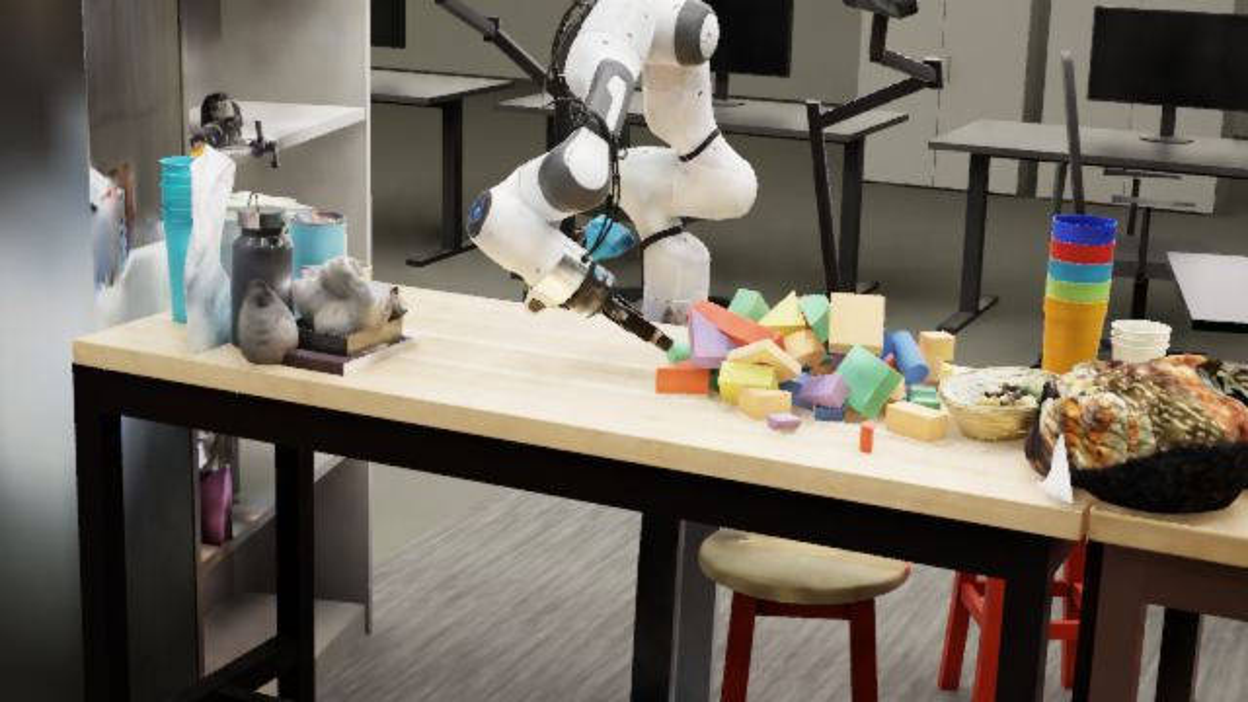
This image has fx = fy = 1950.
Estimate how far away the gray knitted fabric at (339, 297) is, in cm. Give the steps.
Physical size ≈ 14.1 cm
Edges: (296, 310), (388, 284)
Size in the image = √((388 − 296)² + (310 − 284)²) = 96 px
Depth = focal length × physical size / size in the image = 1950 × 14.1 / 96 = 286.4 cm
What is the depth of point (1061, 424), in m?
2.351
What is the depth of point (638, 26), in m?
2.912
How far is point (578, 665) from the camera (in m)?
4.237
